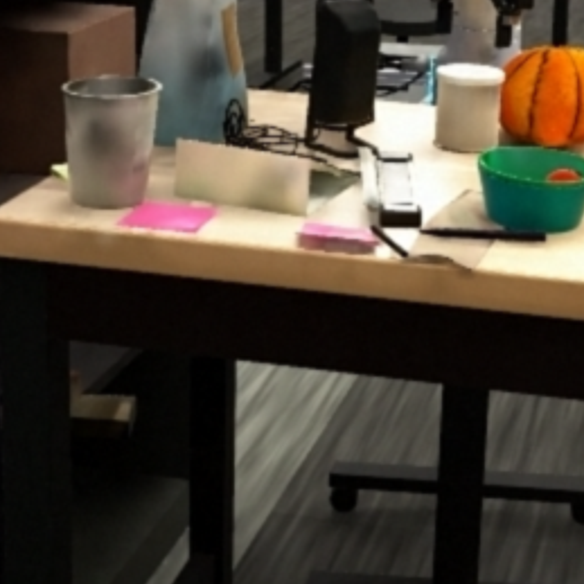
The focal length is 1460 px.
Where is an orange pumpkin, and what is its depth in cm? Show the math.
Pixel: (562, 86)
Edge pixels: (555, 47), (555, 146)
Size in pixels = 146 - 47 = 99 px
True size ~ 11.8 cm
Depth = focal length * true size / size in pixels = 1460 * 11.8 / 99 = 174.0 cm
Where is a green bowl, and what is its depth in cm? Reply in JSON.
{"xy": [515, 181], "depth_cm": 136.6}
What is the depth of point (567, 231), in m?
1.397
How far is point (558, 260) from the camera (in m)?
1.320
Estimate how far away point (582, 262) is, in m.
1.318
